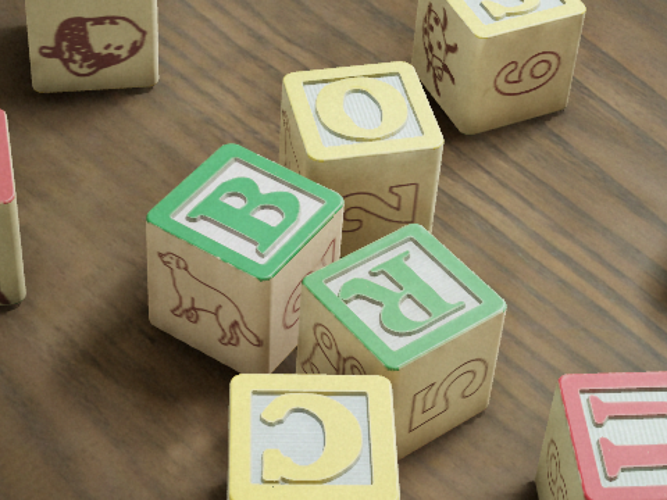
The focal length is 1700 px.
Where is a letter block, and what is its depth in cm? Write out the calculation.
Pixel: (218, 260)
Edges: (189, 345), (278, 164)
Span in pixels = sqrt((278 - 189)^2 + (345 - 164)^2) = 202 px
True span: about 4.2 cm
Distance from the camera = focal length * true span / span in pixels = 1700 * 4.2 / 202 = 35.3 cm
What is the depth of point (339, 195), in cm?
34.6
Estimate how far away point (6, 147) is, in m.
0.350
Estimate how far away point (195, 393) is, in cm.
34.6
